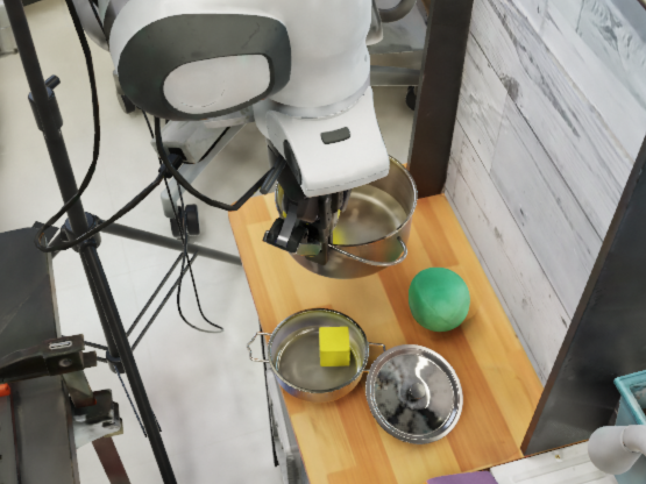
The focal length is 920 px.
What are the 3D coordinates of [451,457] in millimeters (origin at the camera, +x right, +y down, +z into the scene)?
(120, 202, 864)

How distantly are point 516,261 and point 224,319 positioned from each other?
854 millimetres

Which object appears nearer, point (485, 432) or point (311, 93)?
point (311, 93)

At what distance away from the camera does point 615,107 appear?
0.662 metres

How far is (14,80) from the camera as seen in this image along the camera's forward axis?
2108 mm

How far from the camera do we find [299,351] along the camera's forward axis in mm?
939

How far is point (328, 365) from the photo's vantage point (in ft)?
3.034

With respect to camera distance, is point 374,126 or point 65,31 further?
point 65,31

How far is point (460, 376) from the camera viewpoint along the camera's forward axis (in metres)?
0.921

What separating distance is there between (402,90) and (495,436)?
1.311 meters

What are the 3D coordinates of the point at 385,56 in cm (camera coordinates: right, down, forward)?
(14.6, -43.2, 215.6)

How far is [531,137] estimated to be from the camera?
0.820m

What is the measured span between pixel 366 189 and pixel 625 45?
366 millimetres

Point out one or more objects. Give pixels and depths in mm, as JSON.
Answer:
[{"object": "light stand", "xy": [104, 300], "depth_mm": 1288}, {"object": "steel lid", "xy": [407, 398], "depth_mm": 885}, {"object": "green ball", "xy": [444, 300], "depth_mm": 917}, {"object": "small steel pan", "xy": [303, 358], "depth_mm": 933}]

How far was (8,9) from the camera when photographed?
100.4 centimetres

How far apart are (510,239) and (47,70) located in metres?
1.517

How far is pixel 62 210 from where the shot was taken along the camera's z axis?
0.740 metres

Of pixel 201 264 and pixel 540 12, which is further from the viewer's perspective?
pixel 201 264
